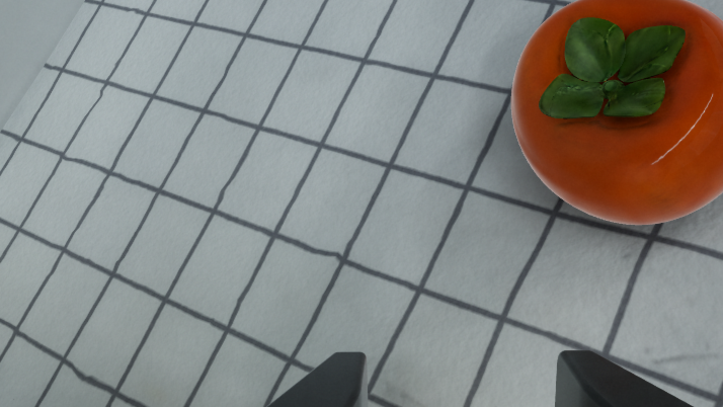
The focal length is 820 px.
Am I right that the point at (x=420, y=257) is closer to the camera than the orange persimmon seen at (x=678, y=98), or not?
Answer:
no
Am I right that the point at (x=221, y=196) is closer to the camera than the point at (x=463, y=362), or not?
Answer:
no
Am I right that the point at (x=638, y=204) is closer to the camera than the point at (x=365, y=173), or not?
Answer:
yes
Am I right that the point at (x=212, y=133) is closer to the camera than the point at (x=590, y=317), or not?
Answer:
no
How distant is the orange persimmon seen at (x=678, y=98) from the point at (x=212, y=133)? A rough figure will do.
Answer:
24 cm
Find the real distance, not the image one, between the point at (x=365, y=173) and the point at (x=463, y=362). A rough figure will do.
Answer:
10 cm
The point at (x=638, y=204) to the point at (x=590, y=317), how far? A rough figure will do.
Answer:
5 cm
Estimate, in the real 3D scene, the distance from the point at (x=221, y=196) to the point at (x=420, y=257). A rough figure will do.
Answer:
11 cm
